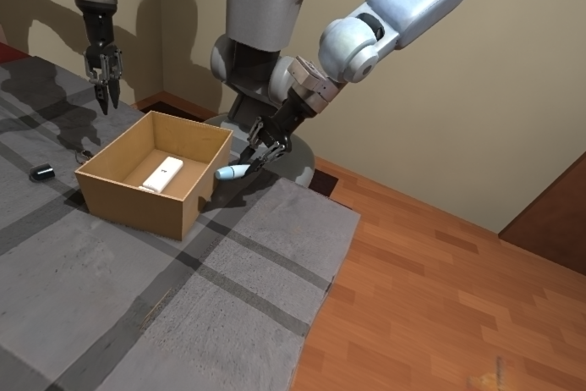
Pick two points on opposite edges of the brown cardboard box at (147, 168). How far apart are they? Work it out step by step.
Physical size ≈ 26.6 cm
Edge pixels: (97, 154), (215, 188)
Size in the image = √((215 - 97)² + (188 - 154)²) = 123 px
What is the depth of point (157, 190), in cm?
75.0
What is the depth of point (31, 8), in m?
1.209
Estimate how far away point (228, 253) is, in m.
0.679
